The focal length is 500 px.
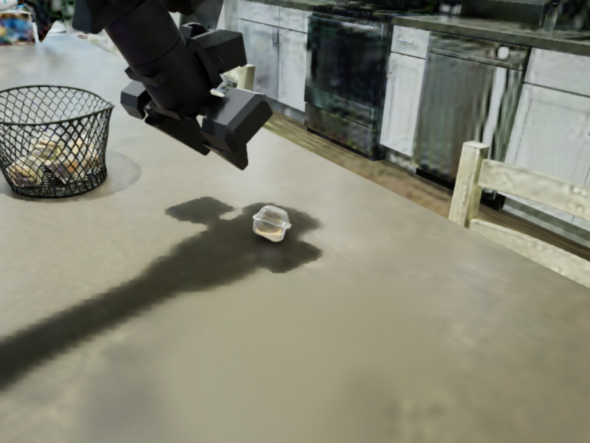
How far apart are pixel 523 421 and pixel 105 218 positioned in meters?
0.49

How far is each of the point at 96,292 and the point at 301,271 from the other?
7.95 inches

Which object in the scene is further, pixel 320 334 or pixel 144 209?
pixel 144 209

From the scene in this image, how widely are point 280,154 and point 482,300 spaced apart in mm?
449

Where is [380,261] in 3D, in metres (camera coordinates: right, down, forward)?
(0.093, 0.044, 0.545)

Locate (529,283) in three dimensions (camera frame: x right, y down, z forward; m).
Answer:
(0.244, 0.064, 0.519)

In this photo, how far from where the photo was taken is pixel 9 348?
40.4 centimetres

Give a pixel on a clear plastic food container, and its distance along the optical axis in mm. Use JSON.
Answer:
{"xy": [270, 228], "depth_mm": 570}

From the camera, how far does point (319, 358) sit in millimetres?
408

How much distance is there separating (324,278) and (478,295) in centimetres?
15.3

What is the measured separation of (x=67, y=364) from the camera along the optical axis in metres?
0.39

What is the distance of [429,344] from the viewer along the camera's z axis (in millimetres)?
428

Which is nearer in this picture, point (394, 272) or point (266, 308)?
point (266, 308)

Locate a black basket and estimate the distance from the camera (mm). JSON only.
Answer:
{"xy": [21, 191], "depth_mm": 650}

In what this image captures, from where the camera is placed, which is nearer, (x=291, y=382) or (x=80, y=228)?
(x=291, y=382)

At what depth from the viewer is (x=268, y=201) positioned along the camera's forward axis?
2.206 ft

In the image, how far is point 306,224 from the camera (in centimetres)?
61.7

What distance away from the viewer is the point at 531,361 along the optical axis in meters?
0.41

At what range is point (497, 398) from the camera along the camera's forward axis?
1.237 ft
